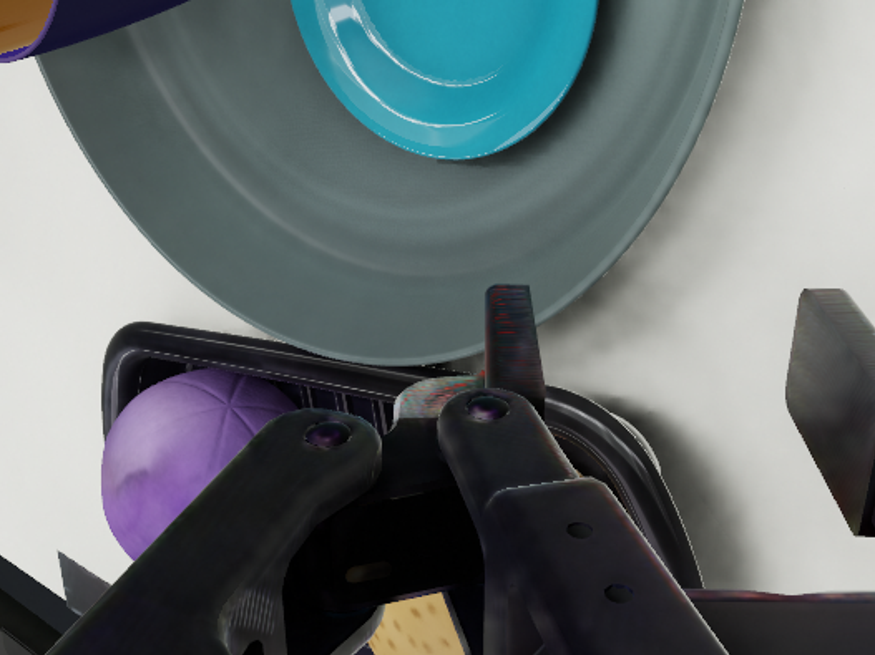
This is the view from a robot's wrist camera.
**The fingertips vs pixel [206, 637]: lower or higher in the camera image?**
higher

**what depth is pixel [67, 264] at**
448 mm

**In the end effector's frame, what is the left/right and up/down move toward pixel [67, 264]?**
left by 200 mm; down by 95 mm

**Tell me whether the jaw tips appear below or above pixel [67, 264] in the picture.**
below

